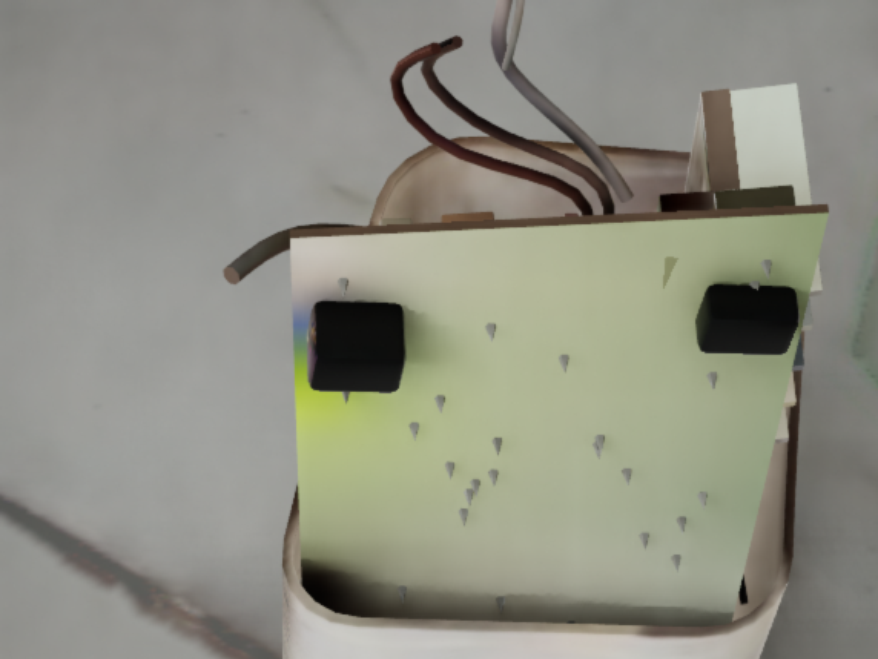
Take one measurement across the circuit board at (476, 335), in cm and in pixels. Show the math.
Real size: about 7.7 cm
Endpoints: (291, 310), (793, 380)
Size in the image = sqrt((793 - 291)^2 + (380 - 310)^2) = 507 px
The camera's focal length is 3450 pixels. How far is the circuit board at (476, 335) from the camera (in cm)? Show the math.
Distance = focal length * real size / size in the image = 3450 * 7.7 / 507 = 52.4 cm
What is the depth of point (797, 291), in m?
0.505
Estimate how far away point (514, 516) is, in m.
0.561
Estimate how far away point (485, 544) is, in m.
0.569
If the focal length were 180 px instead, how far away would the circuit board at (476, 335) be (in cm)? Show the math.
Distance = focal length * real size / size in the image = 180 * 7.7 / 507 = 2.7 cm
